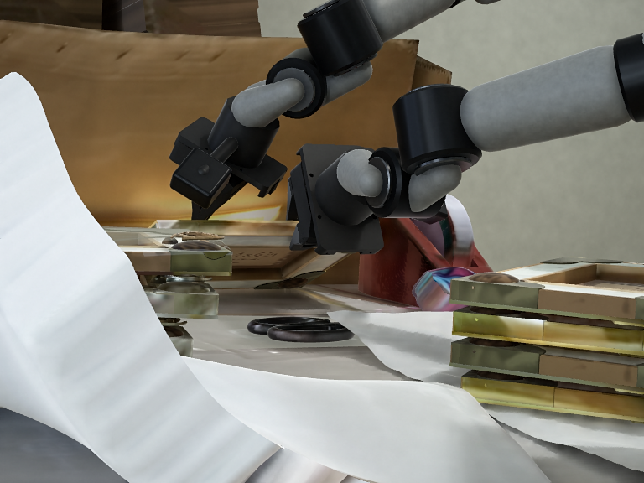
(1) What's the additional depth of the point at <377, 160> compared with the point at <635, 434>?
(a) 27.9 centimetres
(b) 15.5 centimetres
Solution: (a) 27.9 centimetres
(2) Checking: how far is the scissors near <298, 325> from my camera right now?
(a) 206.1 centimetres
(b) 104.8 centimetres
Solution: (b) 104.8 centimetres
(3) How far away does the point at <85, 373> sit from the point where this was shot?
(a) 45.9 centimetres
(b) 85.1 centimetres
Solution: (a) 45.9 centimetres
